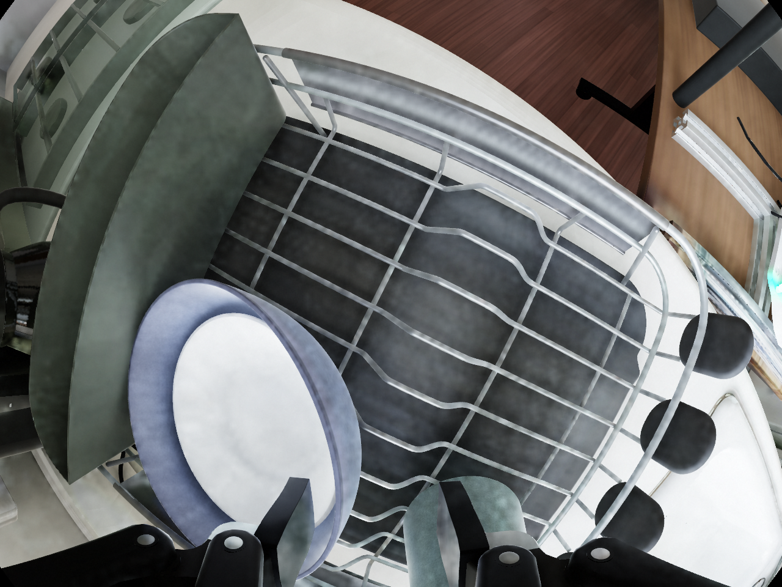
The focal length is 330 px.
Say the move that gets the fingers lined up with the dish rack located at (448, 347). In millimetres, please. right 35mm and up 46mm
How much should the claw move across and up or down to aim at pixel (270, 385)? In millimetres, please. left 72mm and up 19mm
Should the arm shift up or down, in the image from its camera, to be aimed at pixel (189, 131)? up
